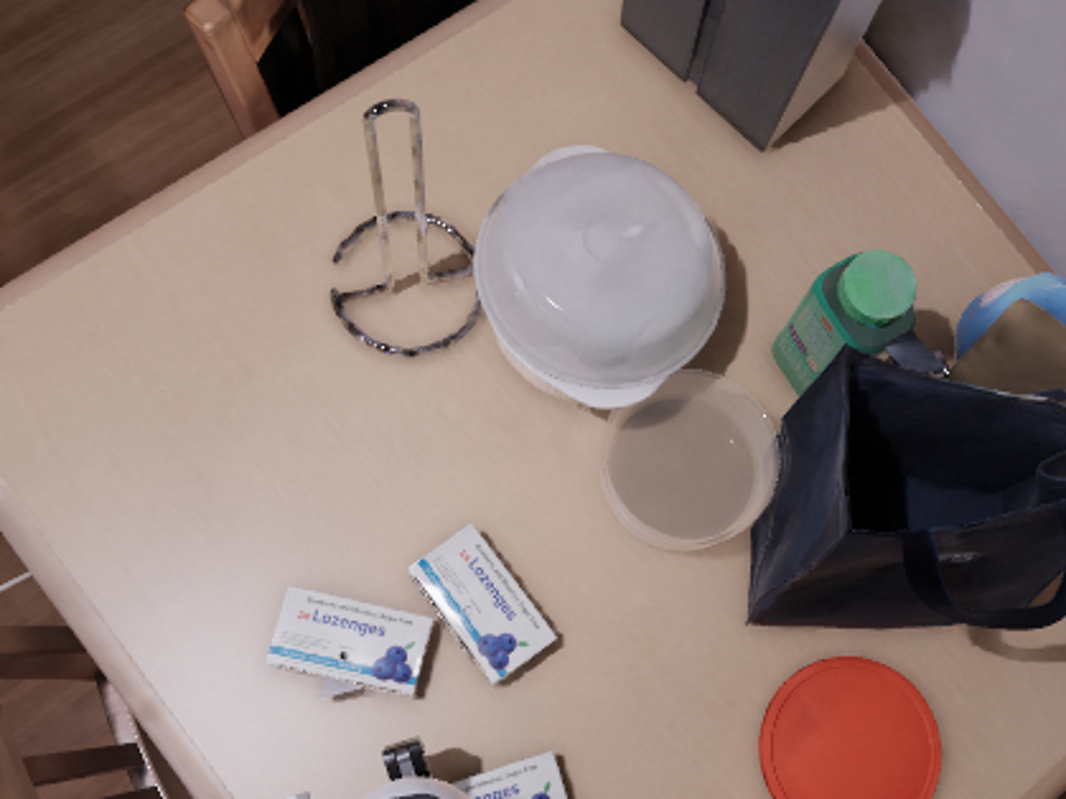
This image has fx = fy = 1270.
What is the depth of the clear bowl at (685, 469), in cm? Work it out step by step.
Real span: about 15.7 cm
Opposite edges: (611, 511), (767, 414)
Span in the image = sqrt((767 - 611)^2 + (511 - 414)^2) = 184 px
Distance from the camera = focal length * real span / span in the image = 1270 * 15.7 / 184 = 108.4 cm
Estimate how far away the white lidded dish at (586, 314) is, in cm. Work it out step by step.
Real span: about 20.2 cm
Opposite edges: (512, 183), (689, 359)
Span in the image = sqrt((689 - 512)^2 + (359 - 183)^2) = 250 px
Distance from the camera = focal length * real span / span in the image = 1270 * 20.2 / 250 = 102.6 cm
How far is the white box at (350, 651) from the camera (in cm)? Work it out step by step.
Real span: about 11.9 cm
Opposite edges: (275, 635), (421, 668)
Span in the image = sqrt((421 - 275)^2 + (668 - 635)^2) = 150 px
Distance from the camera = focal length * real span / span in the image = 1270 * 11.9 / 150 = 100.8 cm
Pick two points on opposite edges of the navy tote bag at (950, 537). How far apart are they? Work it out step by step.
Real span: about 17.8 cm
Opposite edges: (947, 625), (957, 382)
Span in the image = sqrt((957 - 947)^2 + (625 - 382)^2) = 243 px
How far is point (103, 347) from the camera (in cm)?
108.2
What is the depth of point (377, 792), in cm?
68.9
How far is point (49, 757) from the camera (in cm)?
102.3
